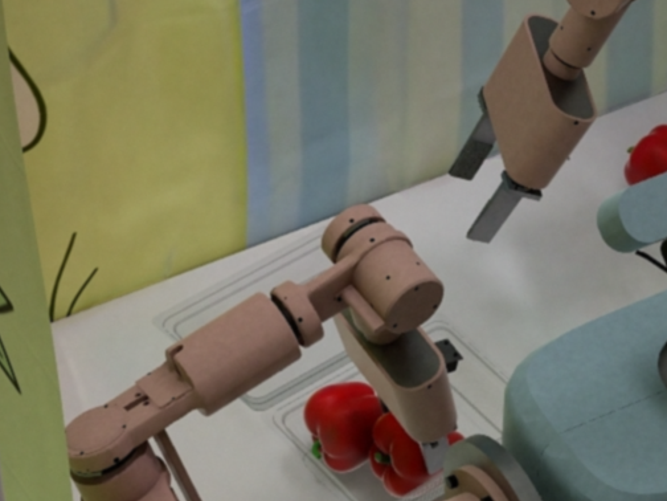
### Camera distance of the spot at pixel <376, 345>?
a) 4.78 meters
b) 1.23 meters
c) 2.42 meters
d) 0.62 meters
c)

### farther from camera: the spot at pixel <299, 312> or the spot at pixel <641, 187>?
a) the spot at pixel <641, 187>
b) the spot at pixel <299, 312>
b)

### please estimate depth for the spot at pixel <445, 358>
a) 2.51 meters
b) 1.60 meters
a)

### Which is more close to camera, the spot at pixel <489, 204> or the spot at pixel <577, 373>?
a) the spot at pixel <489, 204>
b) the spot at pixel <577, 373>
b)

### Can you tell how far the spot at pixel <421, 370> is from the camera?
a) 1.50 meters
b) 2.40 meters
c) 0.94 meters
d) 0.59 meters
b)

